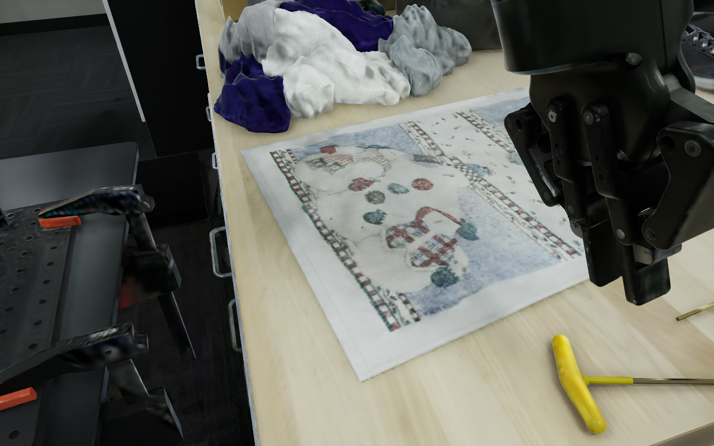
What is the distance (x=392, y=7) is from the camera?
1094 mm

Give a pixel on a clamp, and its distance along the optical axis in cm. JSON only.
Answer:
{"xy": [143, 275], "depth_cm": 54.1}

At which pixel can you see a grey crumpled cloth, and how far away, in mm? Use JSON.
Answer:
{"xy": [439, 48], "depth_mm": 762}

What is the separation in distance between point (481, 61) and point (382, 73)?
219 millimetres

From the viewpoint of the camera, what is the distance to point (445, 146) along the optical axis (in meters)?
0.572

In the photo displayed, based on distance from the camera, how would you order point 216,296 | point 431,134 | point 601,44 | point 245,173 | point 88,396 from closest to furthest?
1. point 601,44
2. point 88,396
3. point 245,173
4. point 431,134
5. point 216,296

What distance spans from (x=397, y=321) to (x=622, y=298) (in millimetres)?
180

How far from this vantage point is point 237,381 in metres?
1.312

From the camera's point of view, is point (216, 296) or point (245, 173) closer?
point (245, 173)

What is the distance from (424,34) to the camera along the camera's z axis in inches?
28.94

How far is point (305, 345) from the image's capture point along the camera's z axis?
0.345 metres

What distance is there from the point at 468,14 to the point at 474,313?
60.3 cm

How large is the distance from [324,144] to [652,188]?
16.33 inches

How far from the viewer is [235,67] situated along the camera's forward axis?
72.3cm

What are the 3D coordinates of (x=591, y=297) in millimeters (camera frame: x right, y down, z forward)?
(186, 59, 376)

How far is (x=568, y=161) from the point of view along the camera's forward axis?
0.236 meters

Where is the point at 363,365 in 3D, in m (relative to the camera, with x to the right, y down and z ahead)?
(0.005, 0.099, 0.328)

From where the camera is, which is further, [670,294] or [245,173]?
[245,173]

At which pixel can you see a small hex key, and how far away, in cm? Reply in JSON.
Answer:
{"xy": [578, 381], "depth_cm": 30.2}

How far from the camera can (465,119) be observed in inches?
24.85

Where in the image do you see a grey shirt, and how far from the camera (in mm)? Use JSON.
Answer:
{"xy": [256, 42], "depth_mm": 666}
